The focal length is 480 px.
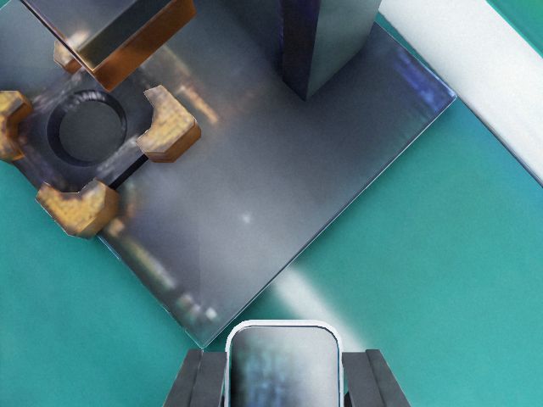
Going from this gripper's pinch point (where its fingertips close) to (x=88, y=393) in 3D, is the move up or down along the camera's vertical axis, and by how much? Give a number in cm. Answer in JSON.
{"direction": "down", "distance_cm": 2.7}

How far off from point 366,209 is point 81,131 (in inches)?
5.22

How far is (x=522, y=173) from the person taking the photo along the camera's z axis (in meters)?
0.225

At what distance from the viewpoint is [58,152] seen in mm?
207

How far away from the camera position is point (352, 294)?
0.711ft

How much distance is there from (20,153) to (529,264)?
229 millimetres

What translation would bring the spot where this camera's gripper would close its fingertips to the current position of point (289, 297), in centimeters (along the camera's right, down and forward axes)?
(0.4, -1.4, 6.4)

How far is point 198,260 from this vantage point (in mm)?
206

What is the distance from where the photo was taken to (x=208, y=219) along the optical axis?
20.8cm

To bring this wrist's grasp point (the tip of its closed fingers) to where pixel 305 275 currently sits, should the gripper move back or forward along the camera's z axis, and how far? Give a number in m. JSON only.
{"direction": "forward", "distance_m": 0.065}

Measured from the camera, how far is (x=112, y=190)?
201 millimetres

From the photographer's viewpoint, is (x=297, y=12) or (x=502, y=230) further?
(x=502, y=230)

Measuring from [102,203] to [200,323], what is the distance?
0.064 m

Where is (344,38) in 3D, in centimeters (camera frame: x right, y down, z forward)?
(2.8, -6.4, 18.6)

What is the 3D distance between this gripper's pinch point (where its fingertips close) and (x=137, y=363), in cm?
8.9

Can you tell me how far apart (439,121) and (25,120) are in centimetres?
18.8

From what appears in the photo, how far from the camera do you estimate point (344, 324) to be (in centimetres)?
21.5

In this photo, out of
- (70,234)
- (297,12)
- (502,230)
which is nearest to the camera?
(297,12)

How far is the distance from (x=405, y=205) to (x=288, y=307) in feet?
0.235

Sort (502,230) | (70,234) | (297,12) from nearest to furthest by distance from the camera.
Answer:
(297,12) < (70,234) < (502,230)

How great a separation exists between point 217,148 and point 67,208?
0.219ft

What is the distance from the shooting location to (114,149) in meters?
0.208

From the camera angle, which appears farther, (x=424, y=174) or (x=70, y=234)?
(x=424, y=174)

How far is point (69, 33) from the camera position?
130mm

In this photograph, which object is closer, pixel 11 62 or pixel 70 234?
pixel 70 234

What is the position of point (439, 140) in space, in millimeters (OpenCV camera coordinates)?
(79, -30, 228)

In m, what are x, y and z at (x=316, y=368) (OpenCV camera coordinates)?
(0.014, 0.052, 0.151)
